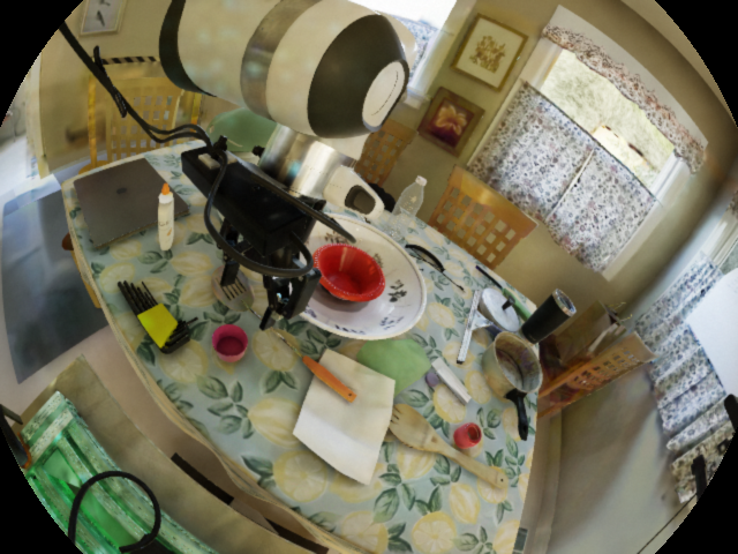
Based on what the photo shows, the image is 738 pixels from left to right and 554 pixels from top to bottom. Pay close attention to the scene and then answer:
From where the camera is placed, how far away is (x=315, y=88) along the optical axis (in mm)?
108

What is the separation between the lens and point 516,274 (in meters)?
1.703

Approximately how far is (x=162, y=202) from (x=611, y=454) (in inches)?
78.40

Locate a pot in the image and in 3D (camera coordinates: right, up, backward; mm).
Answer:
[502,373], at (274, -198, -495)

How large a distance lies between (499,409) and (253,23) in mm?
666

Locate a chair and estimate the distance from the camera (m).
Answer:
(552,366), 1.242 m

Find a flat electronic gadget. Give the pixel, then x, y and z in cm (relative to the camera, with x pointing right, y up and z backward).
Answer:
(111, 197), at (-61.6, 18.9, -43.0)

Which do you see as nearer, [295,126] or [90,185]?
[295,126]

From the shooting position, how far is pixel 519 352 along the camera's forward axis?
604 mm

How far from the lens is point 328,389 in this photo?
1.290 ft

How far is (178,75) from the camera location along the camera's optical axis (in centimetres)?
12.1

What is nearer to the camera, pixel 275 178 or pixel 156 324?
pixel 275 178

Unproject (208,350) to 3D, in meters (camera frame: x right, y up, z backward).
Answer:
(-0.243, -0.111, -0.355)

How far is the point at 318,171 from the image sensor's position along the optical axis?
0.707 ft

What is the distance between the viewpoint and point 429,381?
1.547ft

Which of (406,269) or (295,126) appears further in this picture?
(406,269)

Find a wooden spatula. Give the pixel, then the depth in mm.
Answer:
(419,429), 394 mm

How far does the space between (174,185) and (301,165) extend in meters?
0.609

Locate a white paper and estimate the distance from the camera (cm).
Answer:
[323,406], 36.7 cm

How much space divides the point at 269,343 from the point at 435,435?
312 mm

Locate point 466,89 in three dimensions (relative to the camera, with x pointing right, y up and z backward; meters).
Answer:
(0.580, 1.115, -1.297)

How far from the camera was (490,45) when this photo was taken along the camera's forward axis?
1.070 m
